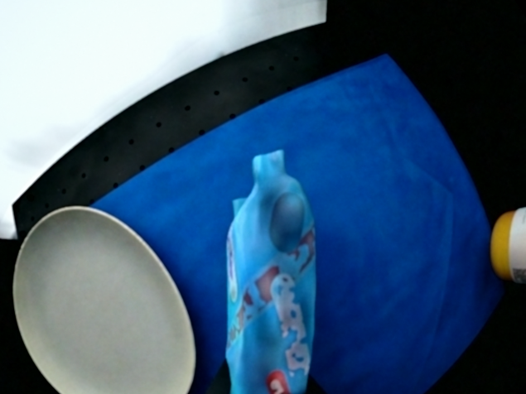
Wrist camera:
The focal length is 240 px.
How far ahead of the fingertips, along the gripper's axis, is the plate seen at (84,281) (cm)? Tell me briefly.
7.5 cm.

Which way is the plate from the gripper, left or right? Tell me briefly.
Left, I think.

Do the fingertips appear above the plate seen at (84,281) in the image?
No.

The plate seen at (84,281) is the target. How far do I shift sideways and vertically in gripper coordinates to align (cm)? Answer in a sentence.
The gripper should go 14.7 cm to the left and 1.0 cm down.

